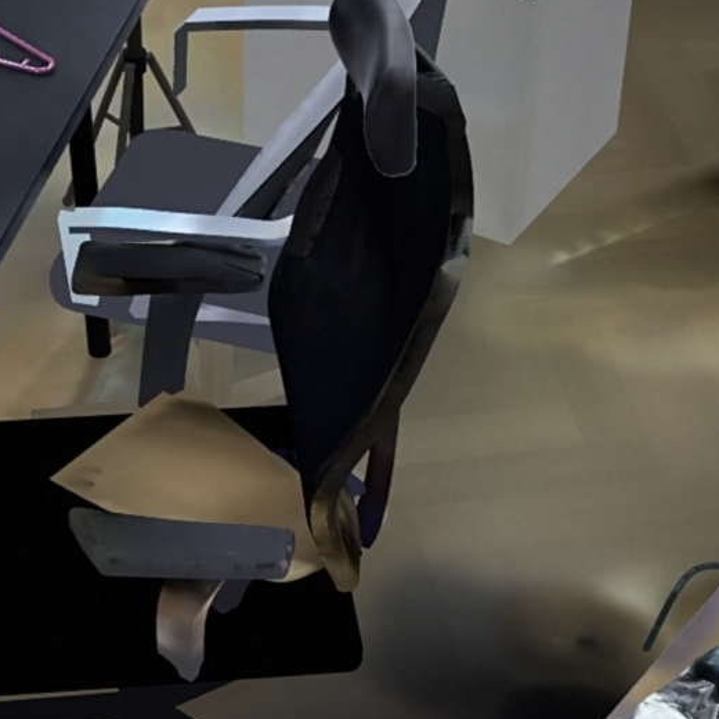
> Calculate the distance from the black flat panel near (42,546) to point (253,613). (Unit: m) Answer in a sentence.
It comes to 0.29 meters.
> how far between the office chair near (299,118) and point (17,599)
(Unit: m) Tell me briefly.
Straight line: 0.82 meters.
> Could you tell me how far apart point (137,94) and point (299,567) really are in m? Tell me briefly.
Around 1.31 meters, point to point.
